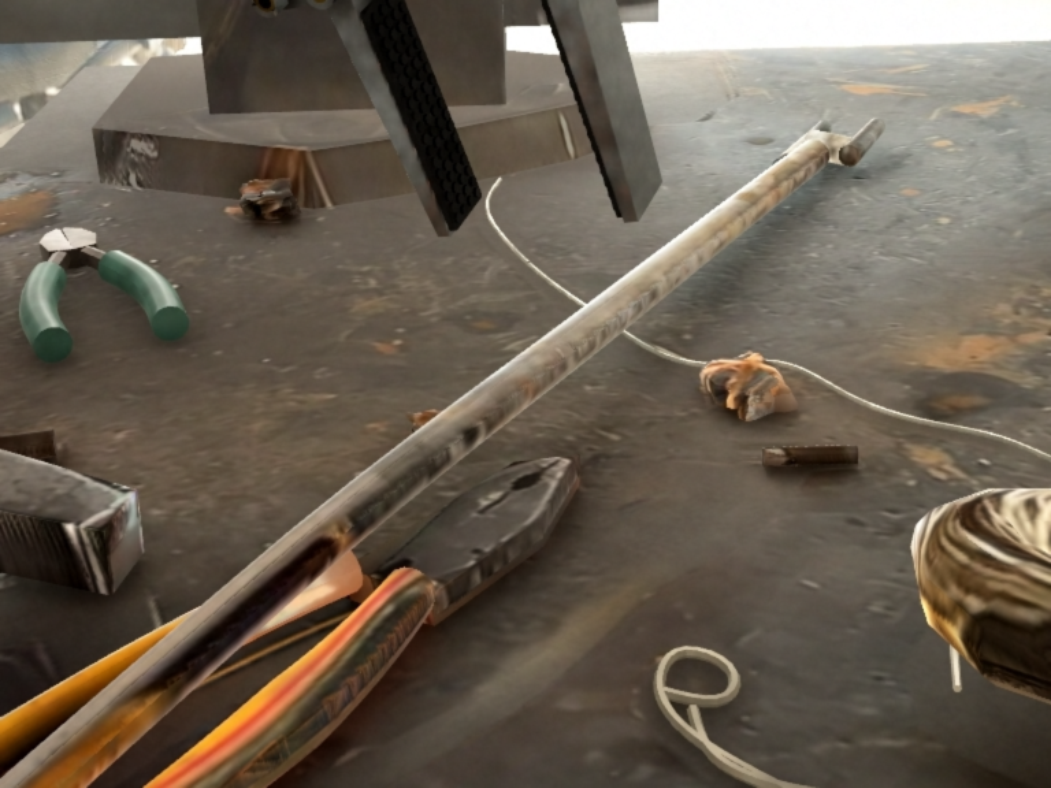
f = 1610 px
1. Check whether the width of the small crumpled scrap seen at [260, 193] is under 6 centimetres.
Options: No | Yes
Yes
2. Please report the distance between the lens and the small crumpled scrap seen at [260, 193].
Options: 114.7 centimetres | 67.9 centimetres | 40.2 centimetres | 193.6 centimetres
67.9 centimetres
